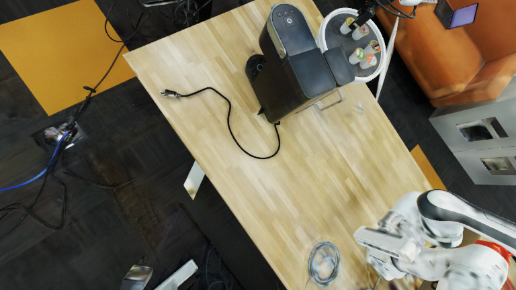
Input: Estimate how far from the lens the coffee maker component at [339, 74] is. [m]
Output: 0.64
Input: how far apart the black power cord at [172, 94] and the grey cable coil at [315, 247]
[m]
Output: 0.82
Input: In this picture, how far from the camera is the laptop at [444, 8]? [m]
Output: 1.88
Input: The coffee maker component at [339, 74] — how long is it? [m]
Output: 0.12
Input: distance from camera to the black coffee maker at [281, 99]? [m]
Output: 0.71
